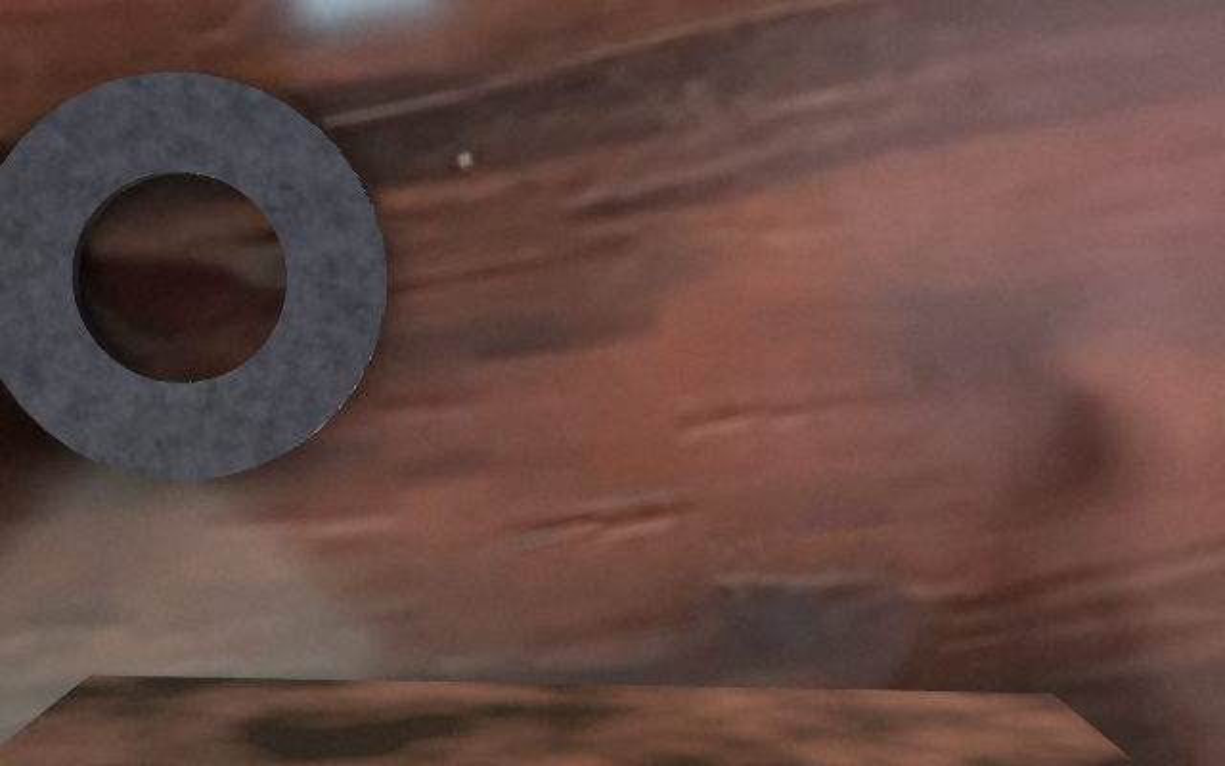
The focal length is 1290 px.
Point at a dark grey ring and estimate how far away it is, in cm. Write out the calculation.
Position in the image: (92, 422)
Edge pixels: (193, 72), (193, 480)
Apparent size = 480 - 72 = 408 px
Physical size ≈ 5.2 cm
Distance from the camera = focal length × physical size / apparent size = 1290 × 5.2 / 408 = 16.4 cm
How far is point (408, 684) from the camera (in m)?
0.091
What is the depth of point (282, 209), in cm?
16.5
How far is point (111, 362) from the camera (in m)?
0.165
